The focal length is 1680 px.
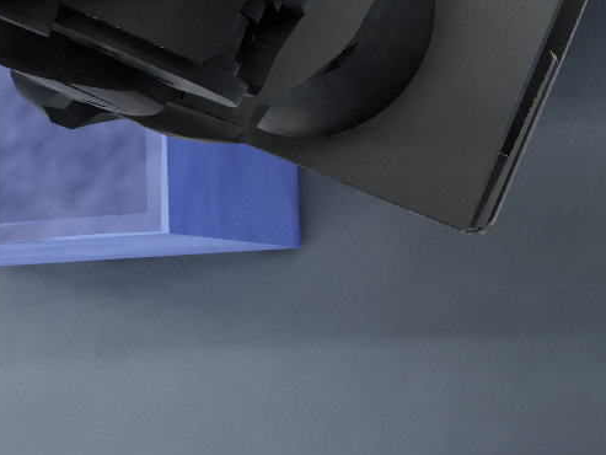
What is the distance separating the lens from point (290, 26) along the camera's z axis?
27.1 centimetres

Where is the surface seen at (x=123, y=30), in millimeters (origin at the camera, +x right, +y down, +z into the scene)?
(-25, -28, 237)

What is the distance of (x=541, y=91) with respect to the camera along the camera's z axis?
15.47 inches

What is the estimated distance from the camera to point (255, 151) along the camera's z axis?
131.4 cm

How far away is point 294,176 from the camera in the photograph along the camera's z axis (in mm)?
1476

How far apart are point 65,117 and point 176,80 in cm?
4.8

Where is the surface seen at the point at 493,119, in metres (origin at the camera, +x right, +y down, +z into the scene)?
(0.041, -0.023, 0.370)

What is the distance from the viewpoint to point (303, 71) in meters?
0.313

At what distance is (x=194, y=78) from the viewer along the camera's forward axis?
248mm

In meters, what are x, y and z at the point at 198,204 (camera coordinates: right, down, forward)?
(-0.070, -0.015, 1.119)

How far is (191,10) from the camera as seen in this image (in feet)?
0.790

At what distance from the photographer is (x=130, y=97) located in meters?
0.263

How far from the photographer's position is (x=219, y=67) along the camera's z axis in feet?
0.841
